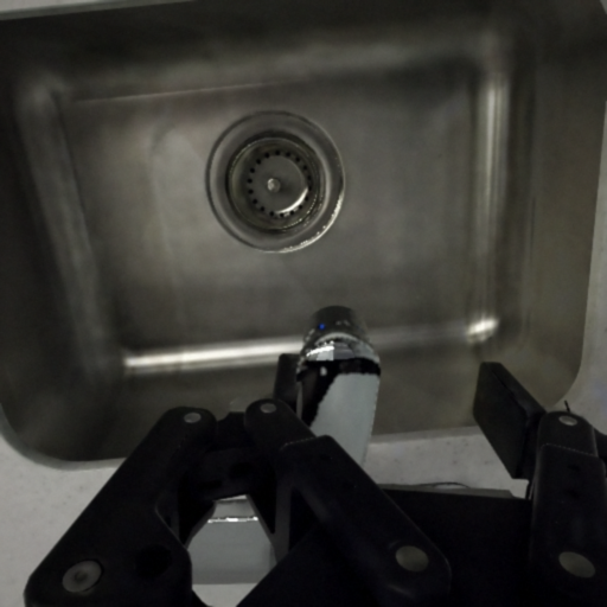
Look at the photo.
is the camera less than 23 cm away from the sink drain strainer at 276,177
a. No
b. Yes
a
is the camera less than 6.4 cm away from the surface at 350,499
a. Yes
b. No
b
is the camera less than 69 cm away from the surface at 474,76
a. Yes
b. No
a
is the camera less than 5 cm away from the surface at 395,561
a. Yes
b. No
b
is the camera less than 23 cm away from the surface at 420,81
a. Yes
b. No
b
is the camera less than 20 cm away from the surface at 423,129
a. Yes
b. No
b
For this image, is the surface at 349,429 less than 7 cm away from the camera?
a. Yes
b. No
b
